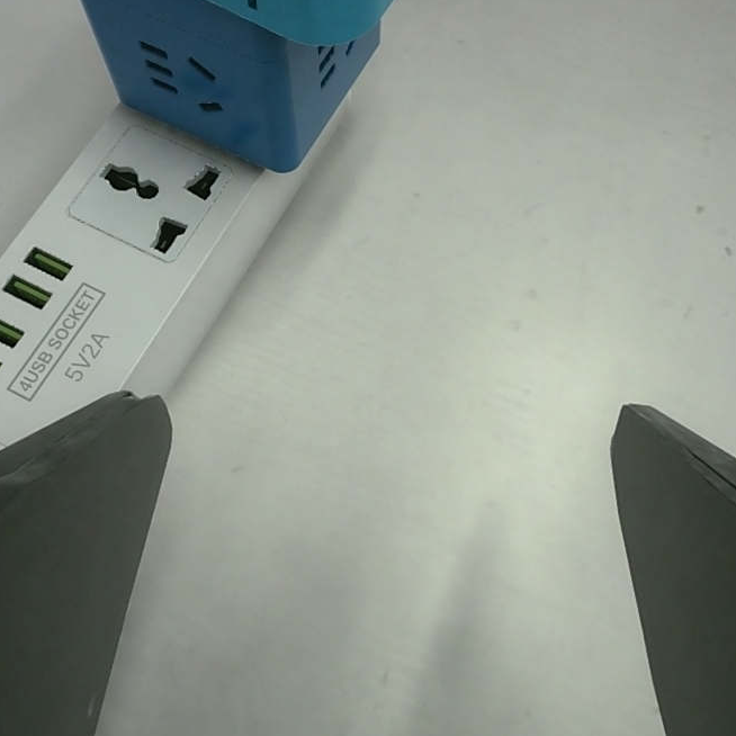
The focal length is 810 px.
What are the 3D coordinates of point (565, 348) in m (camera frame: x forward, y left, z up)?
(0.248, -0.060, 0.006)

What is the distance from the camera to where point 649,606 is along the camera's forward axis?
12.7 cm

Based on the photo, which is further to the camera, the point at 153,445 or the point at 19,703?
the point at 153,445

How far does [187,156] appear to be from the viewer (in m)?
0.231

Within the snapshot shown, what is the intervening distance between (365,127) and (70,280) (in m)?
0.113

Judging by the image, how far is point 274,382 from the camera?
241 millimetres

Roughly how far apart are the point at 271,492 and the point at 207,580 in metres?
0.029

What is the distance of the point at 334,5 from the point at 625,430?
0.098m

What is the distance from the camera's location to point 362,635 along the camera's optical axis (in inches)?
8.52

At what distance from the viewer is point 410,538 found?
22.6 centimetres

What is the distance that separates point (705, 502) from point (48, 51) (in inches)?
10.49

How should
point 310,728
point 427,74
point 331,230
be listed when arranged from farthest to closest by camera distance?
1. point 427,74
2. point 331,230
3. point 310,728

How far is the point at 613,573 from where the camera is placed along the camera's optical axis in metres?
0.224

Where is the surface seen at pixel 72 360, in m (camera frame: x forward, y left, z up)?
(0.208, 0.075, 0.002)

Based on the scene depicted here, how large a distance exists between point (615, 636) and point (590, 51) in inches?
7.83

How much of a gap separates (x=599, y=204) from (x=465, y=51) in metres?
0.075

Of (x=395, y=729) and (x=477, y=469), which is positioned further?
(x=477, y=469)

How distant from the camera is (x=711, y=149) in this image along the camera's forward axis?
10.86 inches

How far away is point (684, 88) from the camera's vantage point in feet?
0.934

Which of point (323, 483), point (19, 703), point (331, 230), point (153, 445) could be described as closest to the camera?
point (19, 703)

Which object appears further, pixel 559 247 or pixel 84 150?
pixel 559 247

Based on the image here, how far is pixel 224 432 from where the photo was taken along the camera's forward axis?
23.5cm

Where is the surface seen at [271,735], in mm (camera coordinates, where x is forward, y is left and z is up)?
(207, 24, -93)
